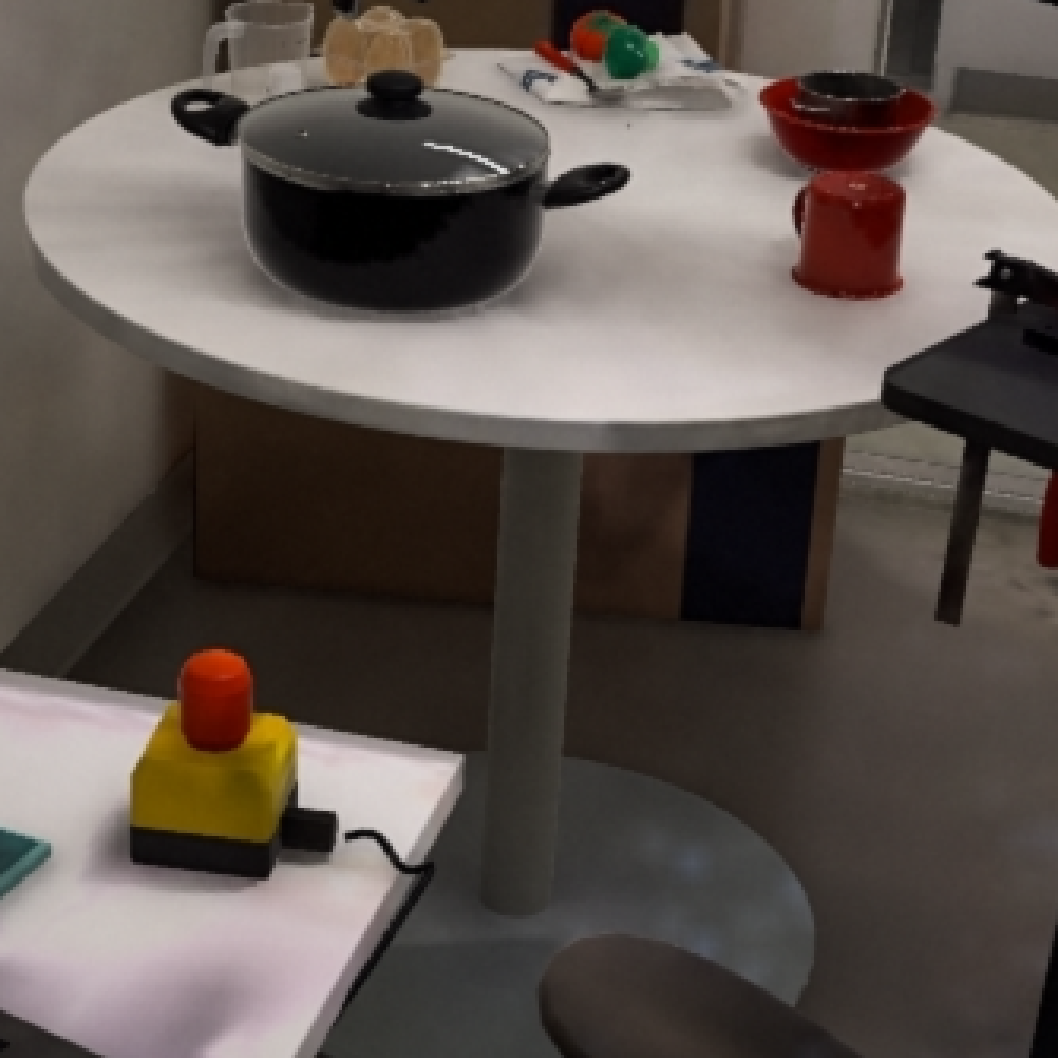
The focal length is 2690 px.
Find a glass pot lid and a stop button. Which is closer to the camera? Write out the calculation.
Glass pot lid: at (432, 150), depth ≈ 204.5 cm
Stop button: at (182, 815), depth ≈ 137.9 cm
Depths: 137.9 < 204.5
Closer to the camera: stop button
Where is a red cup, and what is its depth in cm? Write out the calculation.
Pixel: (841, 216)
Edges: (848, 171), (848, 297)
Span in the image = 297 - 171 = 126 px
Actual span ≈ 10.6 cm
Depth = focal length × actual span / span in the image = 2690 × 10.6 / 126 = 226.3 cm
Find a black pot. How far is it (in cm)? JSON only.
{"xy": [365, 245], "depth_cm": 203.2}
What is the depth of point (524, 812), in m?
2.582
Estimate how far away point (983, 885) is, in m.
2.794
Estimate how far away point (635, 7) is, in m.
3.008
